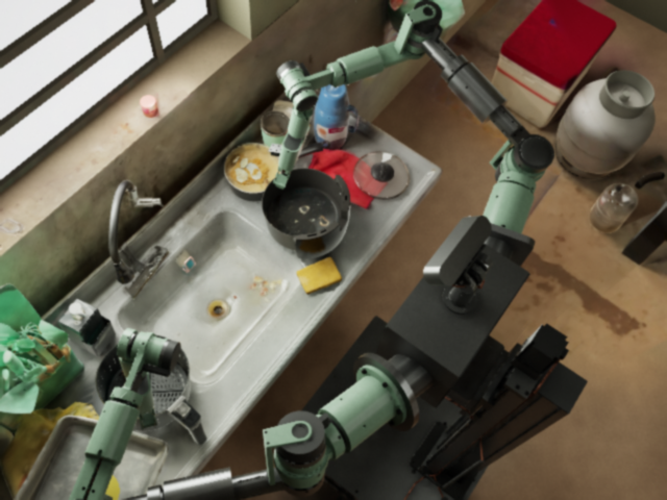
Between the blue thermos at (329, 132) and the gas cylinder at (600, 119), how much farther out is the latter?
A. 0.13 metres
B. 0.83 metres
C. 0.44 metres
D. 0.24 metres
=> B
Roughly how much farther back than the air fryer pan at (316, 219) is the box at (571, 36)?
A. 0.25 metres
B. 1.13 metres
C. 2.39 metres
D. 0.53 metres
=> B
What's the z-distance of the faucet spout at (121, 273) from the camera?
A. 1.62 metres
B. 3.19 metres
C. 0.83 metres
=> A
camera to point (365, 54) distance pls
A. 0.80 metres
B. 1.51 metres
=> B
